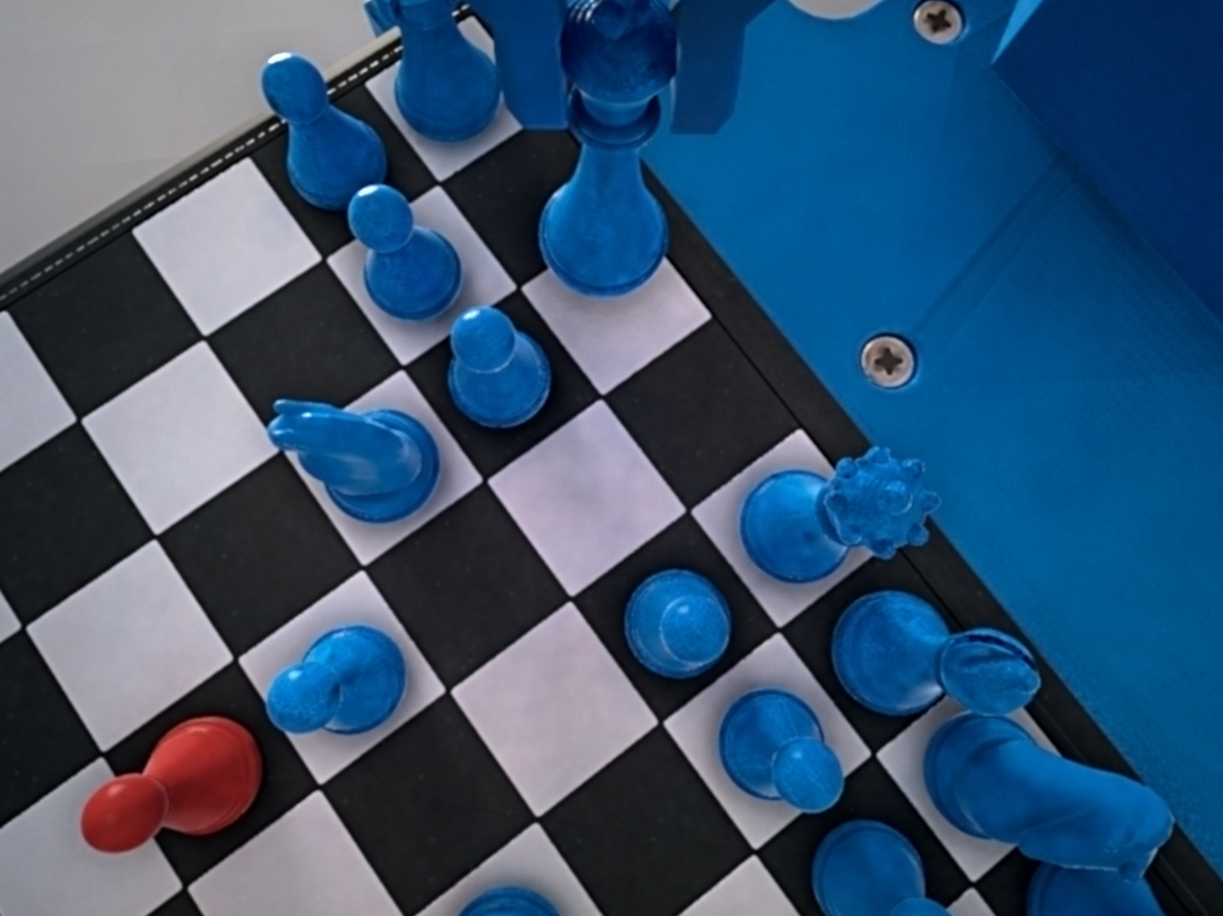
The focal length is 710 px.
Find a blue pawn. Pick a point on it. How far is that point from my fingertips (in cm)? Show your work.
Where the fingertips would meet: at (511, 93), depth ~ 7.0 cm
Blue pawn: at (325, 682), depth ~ 8.2 cm
Ahead = object depth - fingertip depth = 8.2 - 7.0 = 1.2 cm
Right of the fingertips ~ -2.3 cm
Down from the fingertips ~ 6.1 cm
Straight-line distance = sqrt(ahead**2 + right**2 + down**2) = sqrt(1.2**2 + (-2.3)**2 + 6.1**2) = 6.6 cm
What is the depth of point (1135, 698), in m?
0.110
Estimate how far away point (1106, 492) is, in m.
0.114
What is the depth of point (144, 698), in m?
0.100
